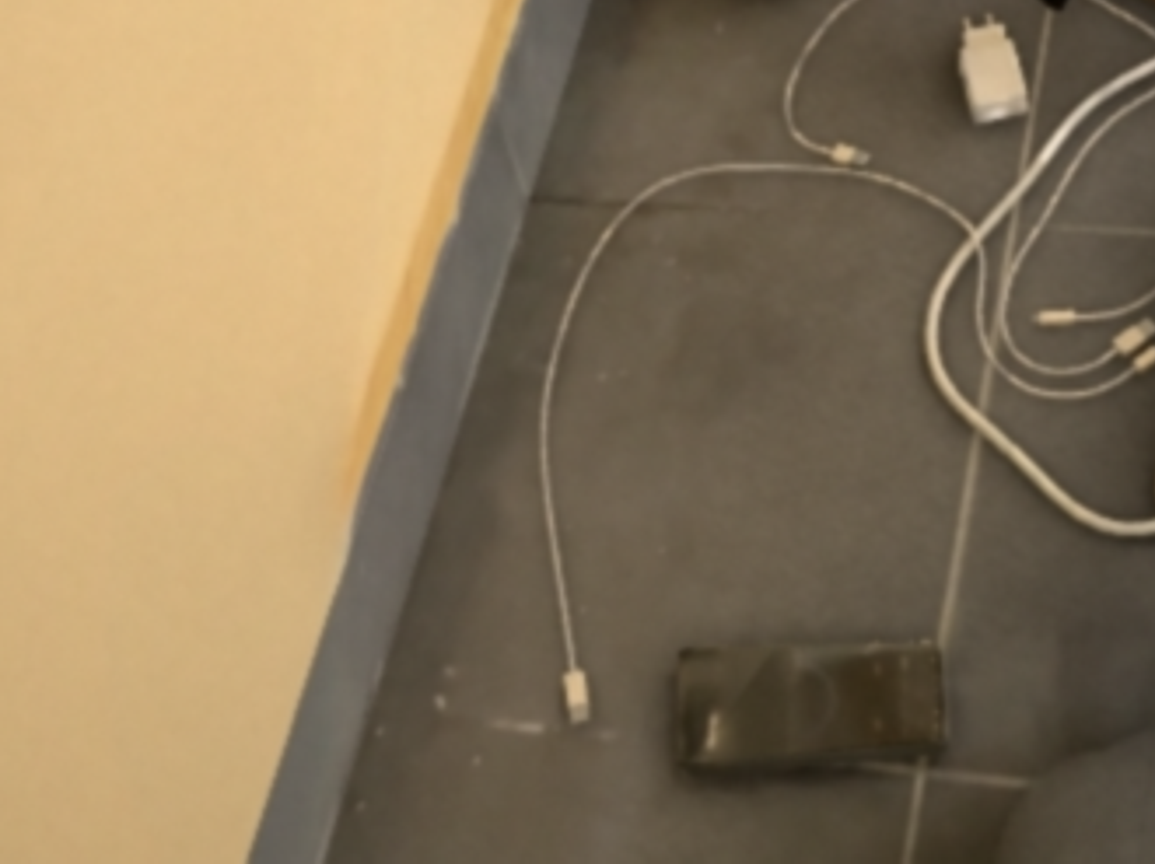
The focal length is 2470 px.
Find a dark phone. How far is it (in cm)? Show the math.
Pixel: (740, 729)
Opposite edges: (679, 712), (947, 701)
Size in the image = sqrt((947 - 679)**2 + (712 - 701)**2) = 268 px
Physical size ~ 17.7 cm
Depth = focal length * physical size / size in the image = 2470 * 17.7 / 268 = 163.1 cm
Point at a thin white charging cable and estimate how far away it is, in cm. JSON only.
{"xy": [572, 687], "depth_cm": 167.1}
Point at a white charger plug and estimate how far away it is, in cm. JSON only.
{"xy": [999, 75], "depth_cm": 191.0}
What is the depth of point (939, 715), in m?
1.595
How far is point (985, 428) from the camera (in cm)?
173.6
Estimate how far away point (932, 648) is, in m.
1.624
